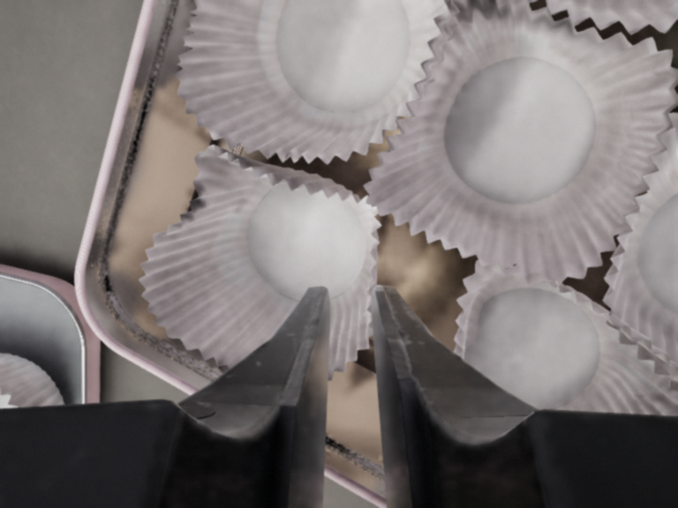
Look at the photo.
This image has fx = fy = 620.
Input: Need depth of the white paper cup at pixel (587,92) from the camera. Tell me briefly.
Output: 16.3 cm from the camera.
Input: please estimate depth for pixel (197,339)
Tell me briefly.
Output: Close to 17.7 cm.
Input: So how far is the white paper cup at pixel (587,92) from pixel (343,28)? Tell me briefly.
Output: The distance is about 6.9 cm.
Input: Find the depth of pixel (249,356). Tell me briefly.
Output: The camera is 10.1 cm from pixel (249,356).
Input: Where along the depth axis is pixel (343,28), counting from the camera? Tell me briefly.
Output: 17.6 cm.
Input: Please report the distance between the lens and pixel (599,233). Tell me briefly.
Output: 14.9 cm, roughly.
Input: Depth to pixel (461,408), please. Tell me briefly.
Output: Depth: 7.8 cm.
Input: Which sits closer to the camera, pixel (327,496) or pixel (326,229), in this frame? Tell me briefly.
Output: Pixel (326,229) is nearer the lens.
